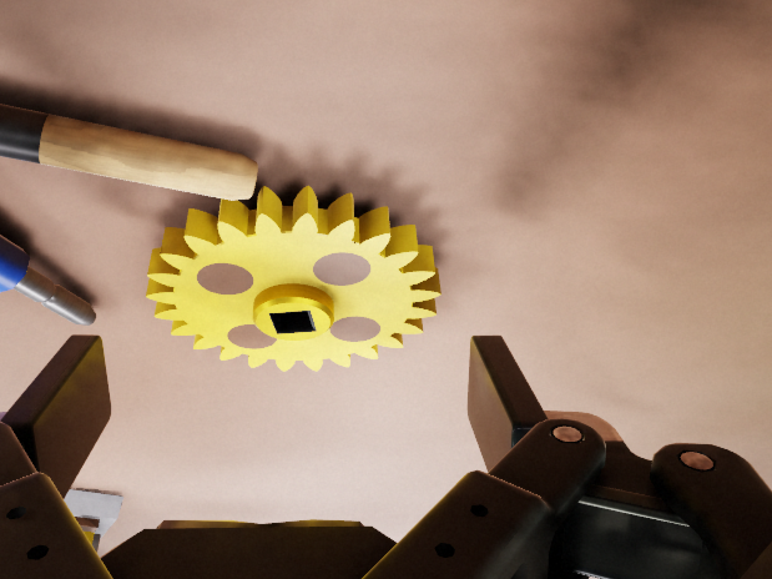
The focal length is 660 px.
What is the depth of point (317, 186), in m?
0.156
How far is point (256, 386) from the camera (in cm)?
24.0
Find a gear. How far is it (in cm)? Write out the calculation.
Location: (321, 305)
Opposite edges: (149, 278), (438, 278)
Span in the image = 438 − 149 = 289 px
Actual span ≈ 7.3 cm
Distance = focal length × actual span ÷ span in the image = 660 × 7.3 ÷ 289 = 16.7 cm
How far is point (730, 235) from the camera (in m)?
0.170
